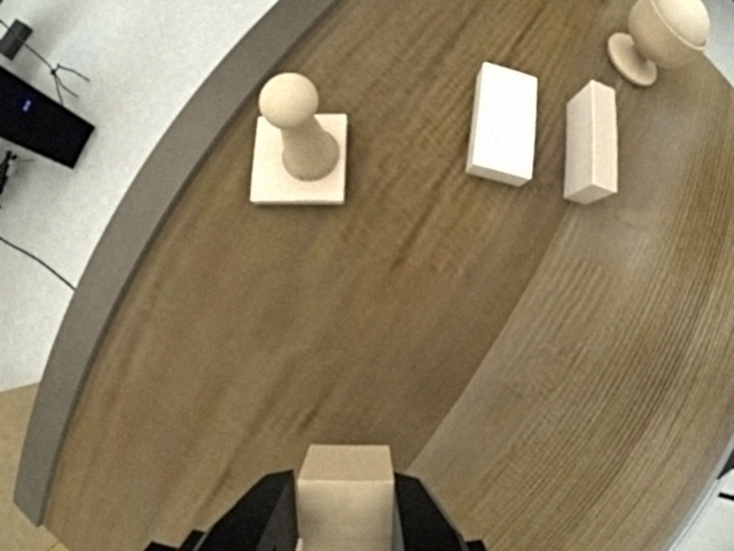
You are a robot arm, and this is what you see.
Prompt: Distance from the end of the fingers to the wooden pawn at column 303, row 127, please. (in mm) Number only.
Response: 131

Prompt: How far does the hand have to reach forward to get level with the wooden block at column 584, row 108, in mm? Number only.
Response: 49

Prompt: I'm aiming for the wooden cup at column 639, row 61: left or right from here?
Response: right

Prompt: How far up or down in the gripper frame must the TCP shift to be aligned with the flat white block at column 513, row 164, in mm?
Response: up: 130

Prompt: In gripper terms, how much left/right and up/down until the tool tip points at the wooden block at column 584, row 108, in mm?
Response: right: 120; up: 164

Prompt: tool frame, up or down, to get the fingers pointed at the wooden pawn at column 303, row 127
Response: up

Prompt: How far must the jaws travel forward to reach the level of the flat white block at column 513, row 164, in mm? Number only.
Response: 55

